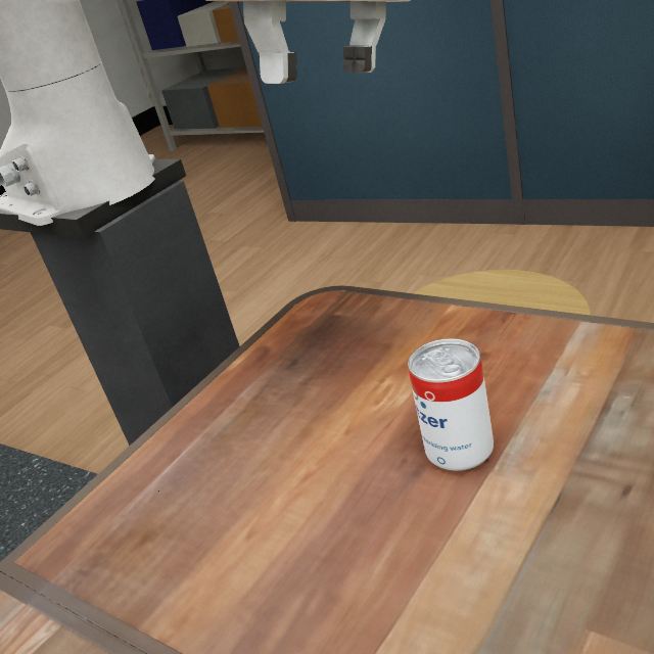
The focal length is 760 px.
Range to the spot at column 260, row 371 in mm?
761
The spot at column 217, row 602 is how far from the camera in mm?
523
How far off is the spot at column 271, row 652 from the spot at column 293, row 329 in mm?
394
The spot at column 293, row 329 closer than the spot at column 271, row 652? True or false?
false
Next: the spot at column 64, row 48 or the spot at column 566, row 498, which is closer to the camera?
spot at column 566, row 498
